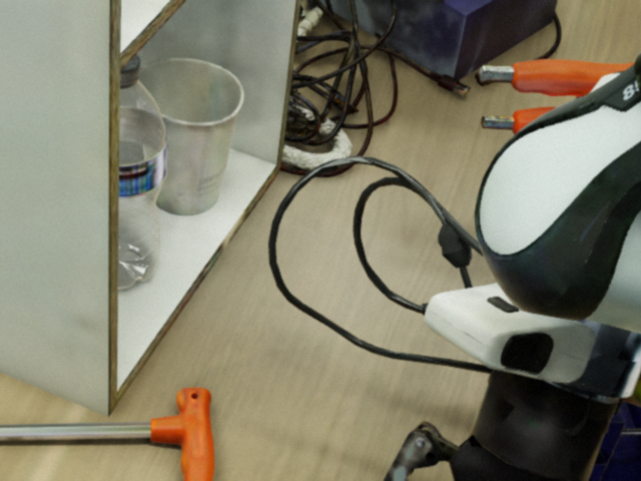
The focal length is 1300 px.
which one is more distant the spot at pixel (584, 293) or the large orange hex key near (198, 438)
large orange hex key near (198, 438)
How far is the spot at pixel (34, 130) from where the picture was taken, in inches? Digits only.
30.9
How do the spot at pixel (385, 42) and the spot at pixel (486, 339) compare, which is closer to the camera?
spot at pixel (486, 339)
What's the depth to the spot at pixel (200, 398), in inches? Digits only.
36.9
